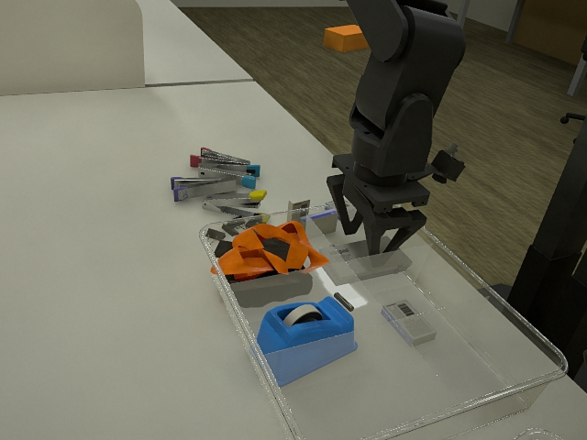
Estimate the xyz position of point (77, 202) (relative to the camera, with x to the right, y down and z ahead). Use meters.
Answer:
(-0.292, -0.024, 0.691)

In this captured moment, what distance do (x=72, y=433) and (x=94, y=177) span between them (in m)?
0.429

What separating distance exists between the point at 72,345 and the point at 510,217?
2.113 m

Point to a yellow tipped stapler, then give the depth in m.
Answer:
(213, 201), 0.692 m

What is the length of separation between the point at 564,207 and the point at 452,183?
1.615 meters

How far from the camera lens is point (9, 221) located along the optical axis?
25.22 inches

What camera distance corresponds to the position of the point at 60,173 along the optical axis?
0.751 meters

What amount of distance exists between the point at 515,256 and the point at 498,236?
5.33 inches

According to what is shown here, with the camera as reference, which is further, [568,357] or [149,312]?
[568,357]

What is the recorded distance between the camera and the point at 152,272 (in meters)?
0.584

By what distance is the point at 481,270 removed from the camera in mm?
1912

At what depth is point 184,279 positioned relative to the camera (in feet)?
1.901

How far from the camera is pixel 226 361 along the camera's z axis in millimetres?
486

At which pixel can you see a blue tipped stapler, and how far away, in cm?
(244, 176), 75.6 cm

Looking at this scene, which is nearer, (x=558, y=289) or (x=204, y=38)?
(x=558, y=289)

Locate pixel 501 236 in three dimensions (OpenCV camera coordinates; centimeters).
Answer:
(84.4, 6.9, 211.8)

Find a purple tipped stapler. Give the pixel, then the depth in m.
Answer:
(182, 192), 0.707 m

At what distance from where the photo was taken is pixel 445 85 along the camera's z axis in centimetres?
48.6

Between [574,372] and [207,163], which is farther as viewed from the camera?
[574,372]

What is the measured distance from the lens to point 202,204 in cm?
71.4
